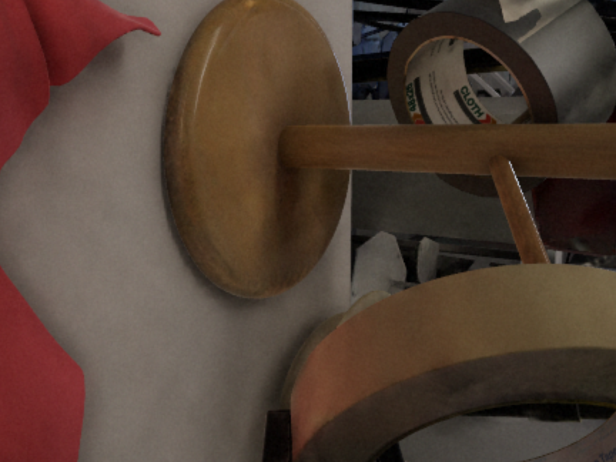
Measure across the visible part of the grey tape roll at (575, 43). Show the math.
Physical size ≈ 9.7 cm
Edge pixels: (396, 38), (611, 38)
Size in pixels = 611 - 396 = 215 px
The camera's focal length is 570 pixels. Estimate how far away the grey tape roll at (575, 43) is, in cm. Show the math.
Depth = focal length × physical size / size in pixels = 570 × 9.7 / 215 = 25.7 cm
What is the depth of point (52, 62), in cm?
17.8
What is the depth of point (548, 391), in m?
0.120
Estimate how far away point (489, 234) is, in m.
1.092
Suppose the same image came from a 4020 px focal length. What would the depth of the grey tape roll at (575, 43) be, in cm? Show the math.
Depth = focal length × physical size / size in pixels = 4020 × 9.7 / 215 = 181.4 cm
